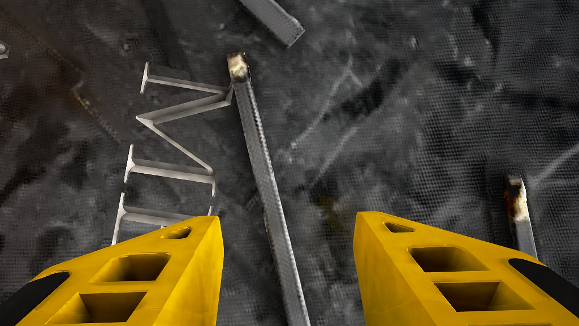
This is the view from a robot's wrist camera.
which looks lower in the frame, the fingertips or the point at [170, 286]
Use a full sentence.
In the frame, the point at [170, 286] appears lower than the fingertips.
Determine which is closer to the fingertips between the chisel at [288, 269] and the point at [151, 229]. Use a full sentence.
Checking the chisel at [288, 269] against the point at [151, 229], the one nearer my gripper is the chisel at [288, 269].
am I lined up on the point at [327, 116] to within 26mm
yes
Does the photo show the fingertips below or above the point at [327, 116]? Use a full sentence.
In the photo, the fingertips are below the point at [327, 116].
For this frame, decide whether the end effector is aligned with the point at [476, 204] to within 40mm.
no
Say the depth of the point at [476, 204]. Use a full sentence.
The point at [476, 204] has a depth from the camera of 141mm.
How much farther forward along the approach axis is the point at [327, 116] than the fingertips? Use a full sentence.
Along the gripper's pointing direction, the point at [327, 116] lies ahead of the fingertips by 53mm.
